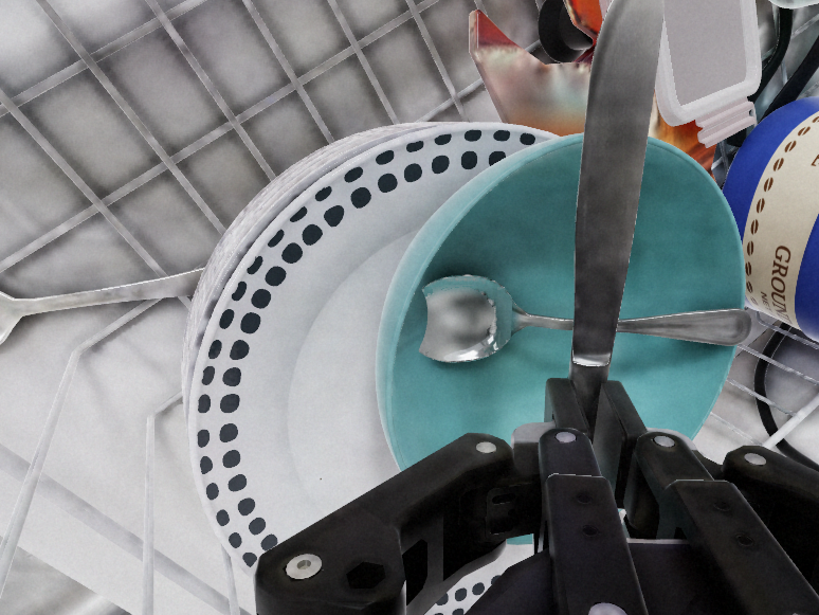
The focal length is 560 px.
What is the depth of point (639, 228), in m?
0.266
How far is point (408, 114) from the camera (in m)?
0.301
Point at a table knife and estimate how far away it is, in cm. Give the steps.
Pixel: (605, 231)
Opposite edges: (576, 202), (638, 210)
Apparent span = sqrt((638 - 576)^2 + (210 - 202)^2) = 63 px
Real span: about 1.6 cm
Distance from the camera = focal length * real span / apparent span = 560 * 1.6 / 63 = 14.2 cm
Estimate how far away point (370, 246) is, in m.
0.235
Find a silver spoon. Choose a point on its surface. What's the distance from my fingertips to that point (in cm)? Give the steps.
Where the fingertips would meet: at (582, 407), depth: about 17.2 cm
Silver spoon: at (465, 329), depth: about 26.4 cm
Forward = object depth - fingertip depth = 26.4 - 17.2 = 9.2 cm
Right of the fingertips: about -4.0 cm
Down from the fingertips: about -3.2 cm
Total distance = sqrt(forward^2 + right^2 + down^2) = sqrt(9.2^2 + (-4.0)^2 + (-3.2)^2) = 10.5 cm
